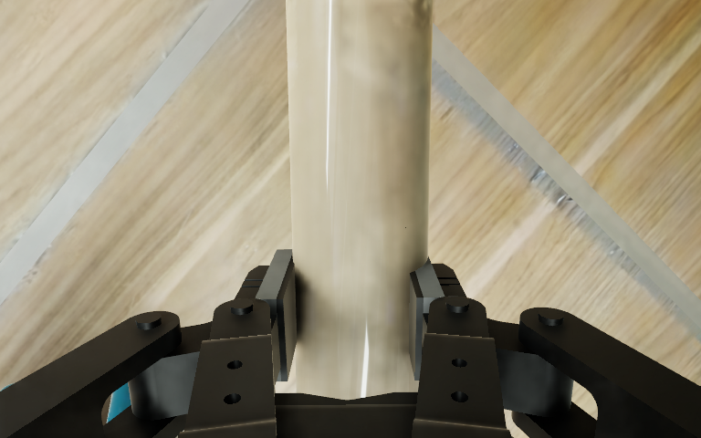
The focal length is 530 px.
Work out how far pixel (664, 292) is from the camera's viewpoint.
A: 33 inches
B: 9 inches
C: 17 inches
C
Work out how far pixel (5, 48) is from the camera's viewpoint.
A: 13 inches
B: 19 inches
A
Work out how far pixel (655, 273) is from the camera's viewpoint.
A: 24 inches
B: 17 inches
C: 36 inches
B
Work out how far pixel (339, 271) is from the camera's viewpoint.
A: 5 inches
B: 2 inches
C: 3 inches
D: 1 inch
A
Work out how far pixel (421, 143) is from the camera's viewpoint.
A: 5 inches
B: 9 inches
A
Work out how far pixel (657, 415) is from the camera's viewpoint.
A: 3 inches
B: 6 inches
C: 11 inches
A
